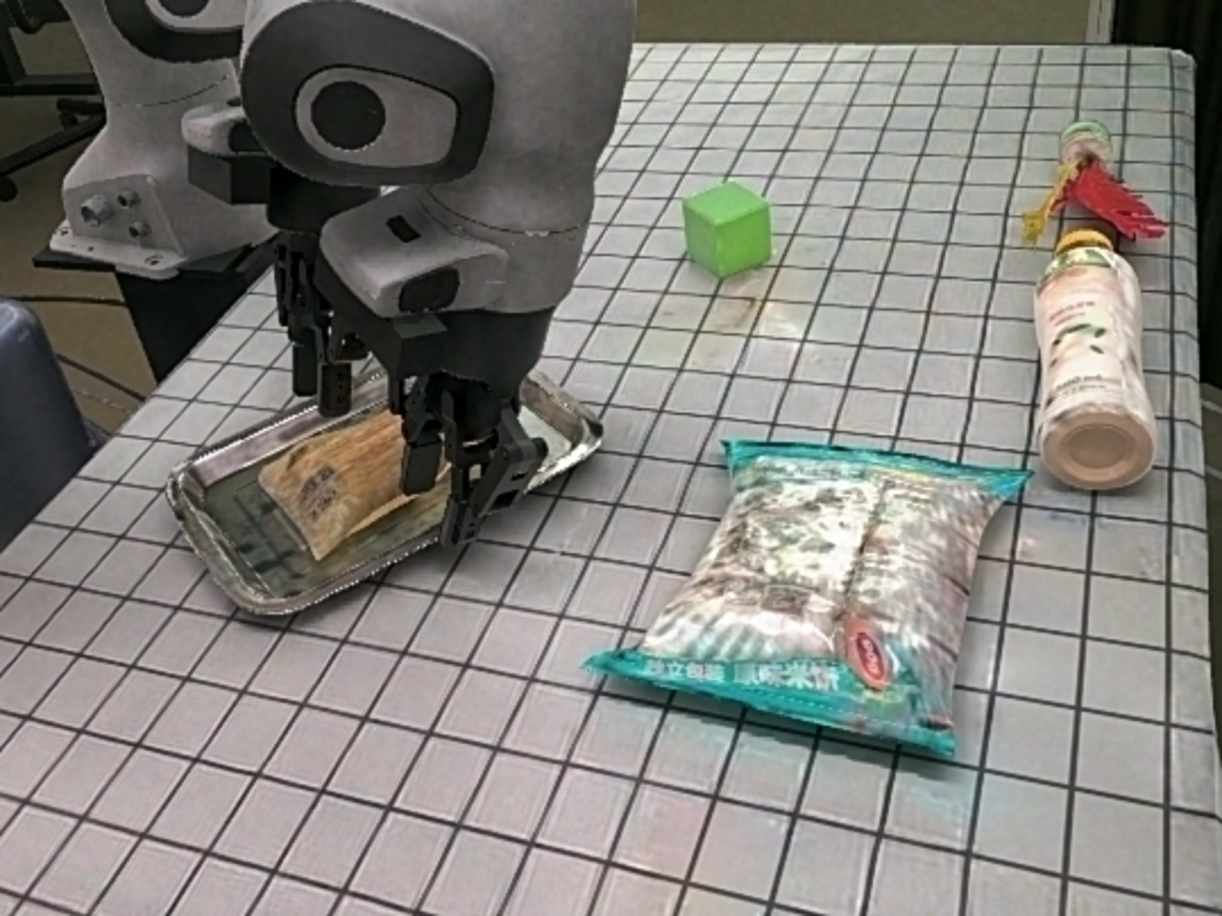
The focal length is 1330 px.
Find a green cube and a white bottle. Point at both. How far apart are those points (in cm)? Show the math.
Green cube: at (737, 211), depth ≈ 97.4 cm
White bottle: at (1082, 413), depth ≈ 72.2 cm
Difference across the image ≈ 20.6 cm
Depth difference = 97.4 − 72.2 = 25.2 cm
Straight-line distance = √(difference across the image² + depth difference²) = √(20.6² + 25.2²) = 32.5 cm
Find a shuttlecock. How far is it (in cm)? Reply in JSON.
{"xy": [1075, 150], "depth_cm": 101.6}
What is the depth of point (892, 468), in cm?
76.1
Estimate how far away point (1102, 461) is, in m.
0.74
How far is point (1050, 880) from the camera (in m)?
0.57
